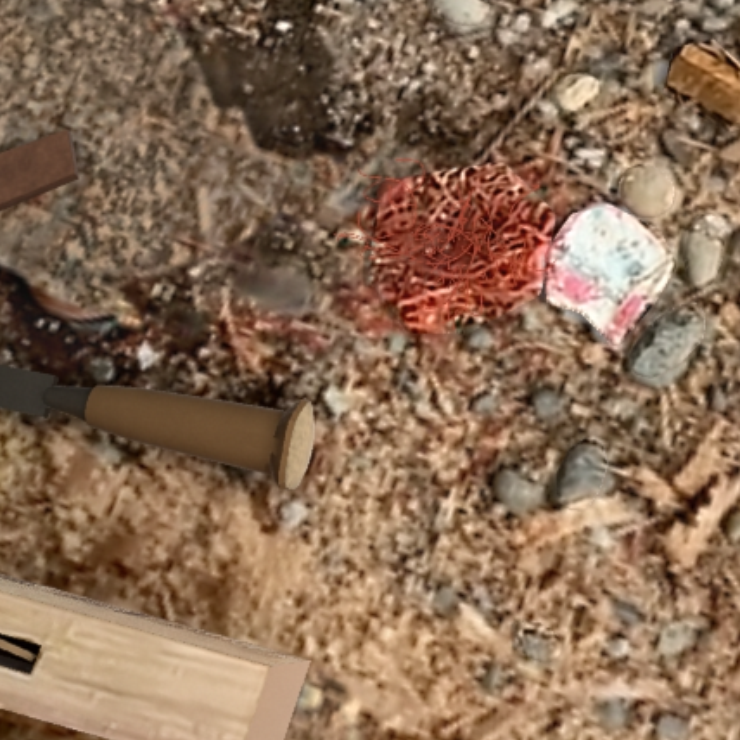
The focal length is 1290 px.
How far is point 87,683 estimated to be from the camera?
1.703ft

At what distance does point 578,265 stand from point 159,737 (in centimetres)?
36.3

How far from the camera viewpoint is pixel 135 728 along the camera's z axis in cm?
51.4

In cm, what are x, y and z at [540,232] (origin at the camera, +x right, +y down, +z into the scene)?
(9.9, -8.0, 74.4)

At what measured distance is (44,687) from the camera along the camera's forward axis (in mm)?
520

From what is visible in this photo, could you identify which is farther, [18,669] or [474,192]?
[474,192]

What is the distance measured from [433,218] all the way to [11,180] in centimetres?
25.3

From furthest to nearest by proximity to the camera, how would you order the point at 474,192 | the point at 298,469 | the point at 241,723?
the point at 474,192 > the point at 298,469 > the point at 241,723

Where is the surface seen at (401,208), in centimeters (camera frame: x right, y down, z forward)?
(1.9, -9.4, 74.9)

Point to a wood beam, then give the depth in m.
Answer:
[118,652], 0.521 m

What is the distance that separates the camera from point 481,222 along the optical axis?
2.437 feet

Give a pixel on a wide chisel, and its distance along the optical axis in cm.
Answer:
(139,415), 71.3 cm

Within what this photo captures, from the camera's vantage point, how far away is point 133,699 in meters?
0.517

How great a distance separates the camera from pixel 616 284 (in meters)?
0.732

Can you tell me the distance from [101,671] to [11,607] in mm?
45

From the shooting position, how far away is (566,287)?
28.87 inches

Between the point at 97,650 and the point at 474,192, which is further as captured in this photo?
the point at 474,192

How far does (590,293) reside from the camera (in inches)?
28.77

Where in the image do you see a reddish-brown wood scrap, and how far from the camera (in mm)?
[12, 185], 769 mm

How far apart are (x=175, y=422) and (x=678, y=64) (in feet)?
1.188
